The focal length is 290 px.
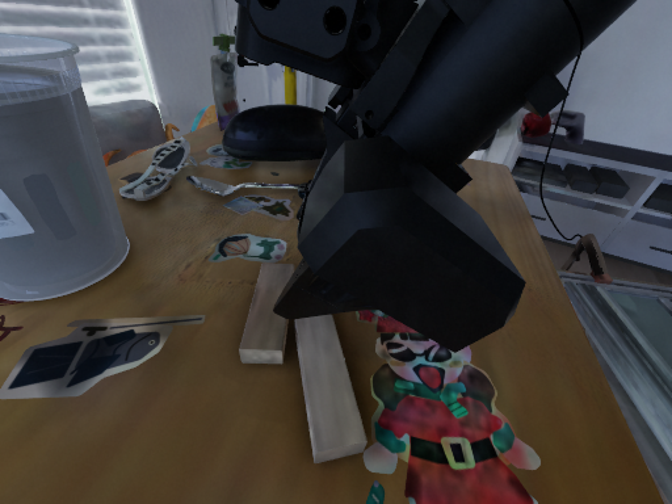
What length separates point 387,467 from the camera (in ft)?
0.46

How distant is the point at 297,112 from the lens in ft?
1.25

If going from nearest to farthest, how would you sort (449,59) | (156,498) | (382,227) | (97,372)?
(382,227), (449,59), (156,498), (97,372)

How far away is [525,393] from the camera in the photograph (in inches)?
6.93

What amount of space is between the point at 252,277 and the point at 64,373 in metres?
0.12

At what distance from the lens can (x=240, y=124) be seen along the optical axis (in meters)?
0.38

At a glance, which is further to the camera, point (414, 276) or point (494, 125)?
point (494, 125)

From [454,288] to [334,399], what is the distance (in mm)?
107

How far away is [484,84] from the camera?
0.328 feet

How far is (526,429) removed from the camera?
0.16 m

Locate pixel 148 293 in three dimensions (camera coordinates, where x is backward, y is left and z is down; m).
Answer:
(-0.211, 0.134, 0.030)

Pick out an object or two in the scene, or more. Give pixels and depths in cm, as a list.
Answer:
- white sunglasses (175, 159): 36.7 cm
- wooden block (316, 335): 17.8 cm
- black glasses case (292, 125): 37.9 cm
- food pouch (227, 63): 45.9 cm
- spoon (217, 185): 33.5 cm

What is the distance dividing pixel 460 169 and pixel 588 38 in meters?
0.05

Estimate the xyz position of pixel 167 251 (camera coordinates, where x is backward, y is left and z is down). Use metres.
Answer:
(-0.248, 0.142, -0.001)

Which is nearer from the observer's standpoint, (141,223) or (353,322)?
(353,322)

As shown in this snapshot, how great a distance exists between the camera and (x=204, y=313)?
20.2cm

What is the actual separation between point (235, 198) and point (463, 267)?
0.981ft

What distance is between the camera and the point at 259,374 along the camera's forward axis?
0.561 feet
